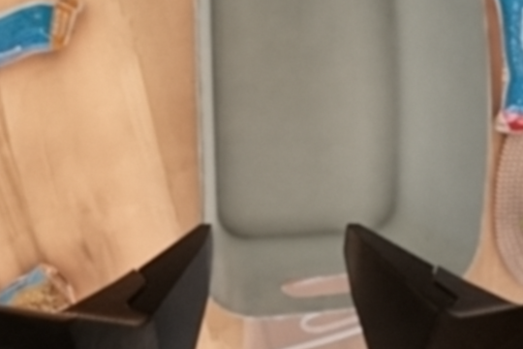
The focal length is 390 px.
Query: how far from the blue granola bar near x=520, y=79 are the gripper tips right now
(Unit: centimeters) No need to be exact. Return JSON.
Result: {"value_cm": 23}
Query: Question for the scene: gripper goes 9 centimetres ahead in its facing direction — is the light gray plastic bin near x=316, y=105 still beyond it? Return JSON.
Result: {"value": true}
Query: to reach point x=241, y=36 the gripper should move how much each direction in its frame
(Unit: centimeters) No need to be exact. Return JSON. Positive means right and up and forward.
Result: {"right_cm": -1, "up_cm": 5, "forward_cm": 14}
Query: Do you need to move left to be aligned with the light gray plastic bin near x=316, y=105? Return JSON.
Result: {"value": false}
